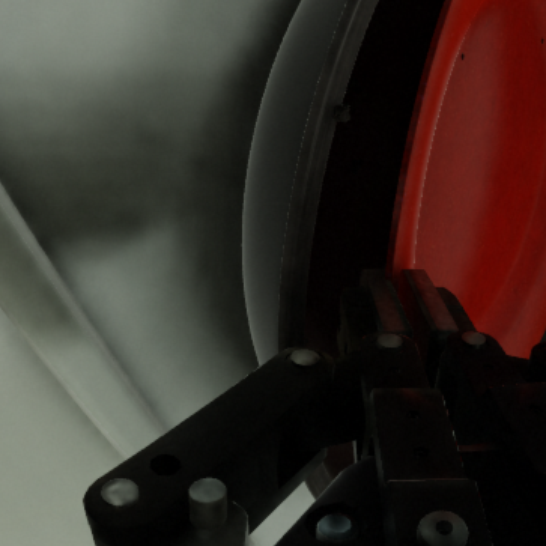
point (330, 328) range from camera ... 23.7 centimetres
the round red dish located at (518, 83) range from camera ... 24.6 centimetres
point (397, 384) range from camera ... 11.0 centimetres
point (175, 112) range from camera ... 16.5 centimetres
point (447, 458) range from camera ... 8.4 centimetres
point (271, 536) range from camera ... 27.3 centimetres
